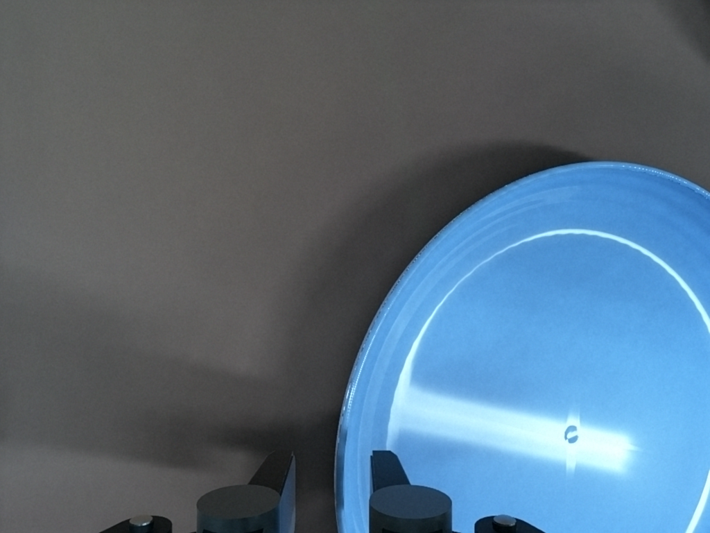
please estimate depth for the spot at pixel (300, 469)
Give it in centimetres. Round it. 20 centimetres
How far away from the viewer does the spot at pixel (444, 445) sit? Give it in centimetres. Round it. 21 centimetres
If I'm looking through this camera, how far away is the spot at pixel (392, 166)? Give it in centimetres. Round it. 21 centimetres
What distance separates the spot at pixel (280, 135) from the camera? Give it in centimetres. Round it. 20 centimetres
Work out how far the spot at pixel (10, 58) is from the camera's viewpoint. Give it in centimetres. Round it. 17 centimetres
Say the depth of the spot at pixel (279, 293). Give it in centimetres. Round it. 20 centimetres
